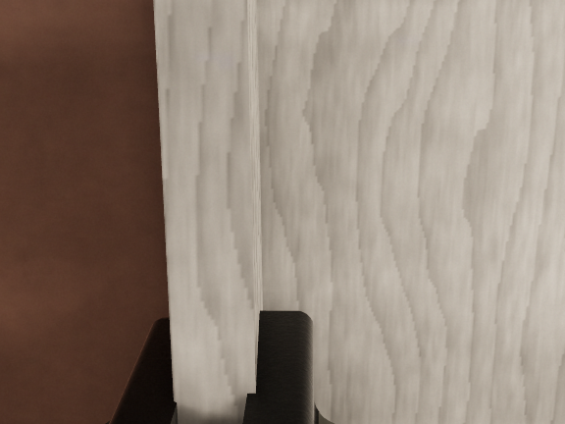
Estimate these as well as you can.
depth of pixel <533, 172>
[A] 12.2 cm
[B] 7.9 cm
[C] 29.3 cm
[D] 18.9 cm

[A] 12.2 cm

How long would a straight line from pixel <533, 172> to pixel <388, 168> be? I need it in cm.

2.0 cm.

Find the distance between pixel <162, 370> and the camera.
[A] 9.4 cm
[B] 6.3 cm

[A] 9.4 cm

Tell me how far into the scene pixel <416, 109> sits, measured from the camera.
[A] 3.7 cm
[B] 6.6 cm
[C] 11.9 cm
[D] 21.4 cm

[C] 11.9 cm

